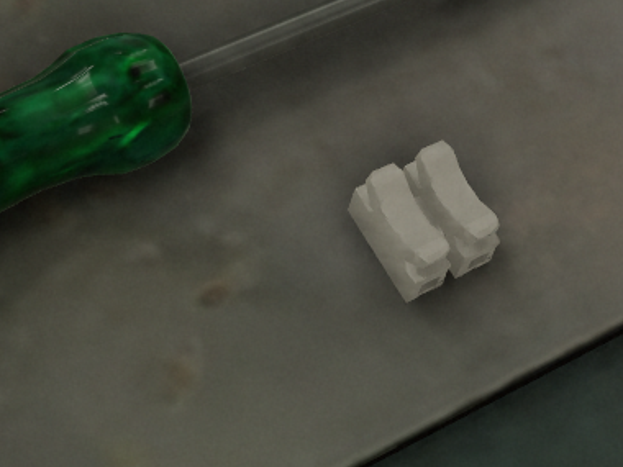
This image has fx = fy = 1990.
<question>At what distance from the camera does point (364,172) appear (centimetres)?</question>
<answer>33.8 centimeters.</answer>
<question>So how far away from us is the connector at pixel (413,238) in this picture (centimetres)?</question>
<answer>32.0 centimeters.</answer>
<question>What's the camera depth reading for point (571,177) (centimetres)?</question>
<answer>34.4 centimeters.</answer>
